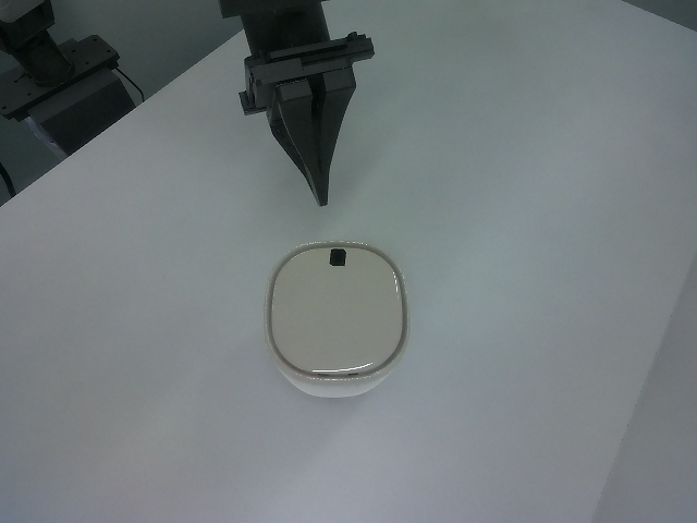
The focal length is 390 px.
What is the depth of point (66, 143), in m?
0.65
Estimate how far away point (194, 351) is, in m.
0.46
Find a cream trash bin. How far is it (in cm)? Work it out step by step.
Position in the image: (323, 290)
Edge pixels: (337, 241), (337, 397)
Apparent size = 397 - 241 = 156 px
Real size ≈ 14.7 cm
Depth = focal length · real size / apparent size = 390 · 14.7 / 156 = 36.8 cm
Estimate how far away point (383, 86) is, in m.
0.66
